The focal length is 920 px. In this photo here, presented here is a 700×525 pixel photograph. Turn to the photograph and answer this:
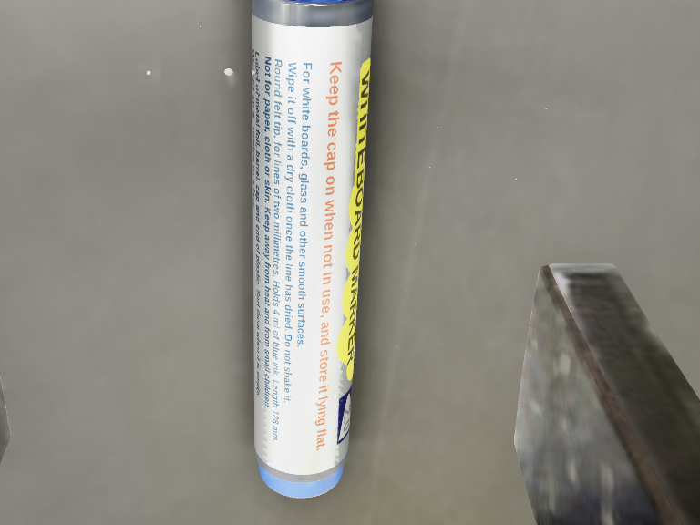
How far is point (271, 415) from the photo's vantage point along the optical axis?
0.534 ft

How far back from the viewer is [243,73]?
0.491 ft

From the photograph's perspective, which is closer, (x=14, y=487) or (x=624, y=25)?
(x=624, y=25)

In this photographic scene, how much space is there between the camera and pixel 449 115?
15.5 centimetres

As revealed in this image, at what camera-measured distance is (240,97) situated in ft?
0.497

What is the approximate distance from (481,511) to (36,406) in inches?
3.74

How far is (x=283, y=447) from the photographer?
0.165 metres

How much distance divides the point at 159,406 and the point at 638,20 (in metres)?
0.112

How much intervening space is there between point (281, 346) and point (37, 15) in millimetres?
66

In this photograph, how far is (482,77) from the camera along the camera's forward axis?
0.152m

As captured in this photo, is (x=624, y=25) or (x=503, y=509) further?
(x=503, y=509)

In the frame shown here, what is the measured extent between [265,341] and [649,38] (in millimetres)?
80

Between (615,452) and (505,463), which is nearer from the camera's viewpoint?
(615,452)

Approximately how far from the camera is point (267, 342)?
15.6 cm

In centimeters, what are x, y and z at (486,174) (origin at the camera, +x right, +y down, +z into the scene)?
(2.3, -1.5, 16.0)

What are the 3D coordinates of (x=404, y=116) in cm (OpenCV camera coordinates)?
(0.9, -2.4, 15.4)

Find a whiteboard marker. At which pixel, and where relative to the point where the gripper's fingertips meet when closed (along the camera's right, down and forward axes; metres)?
(300,209), offset (0.001, -0.015, 0.050)

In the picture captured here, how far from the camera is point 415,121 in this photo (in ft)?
0.509
